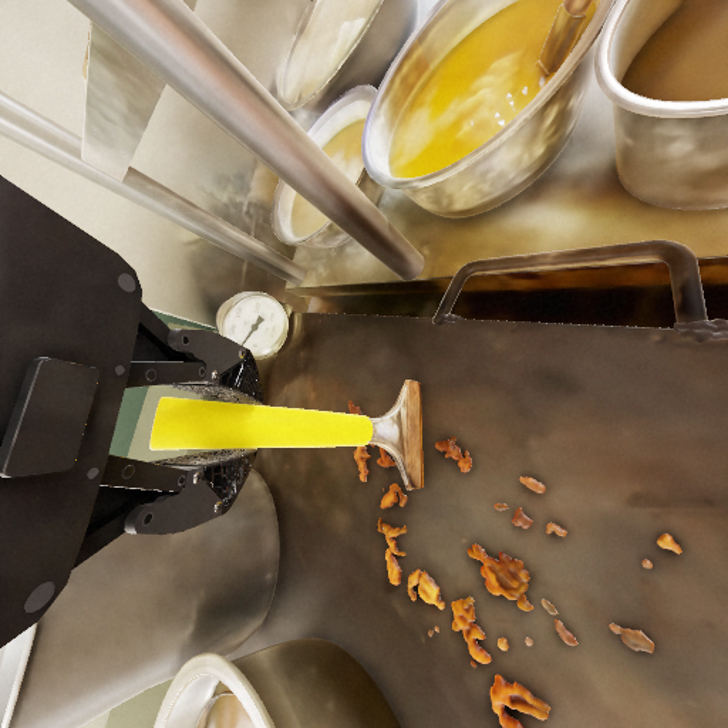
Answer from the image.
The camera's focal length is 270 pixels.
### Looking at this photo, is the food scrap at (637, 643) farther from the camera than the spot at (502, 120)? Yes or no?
No

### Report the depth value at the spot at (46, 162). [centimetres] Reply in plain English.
About 38.3 cm from the camera.

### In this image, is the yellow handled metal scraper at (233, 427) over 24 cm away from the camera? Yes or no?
No

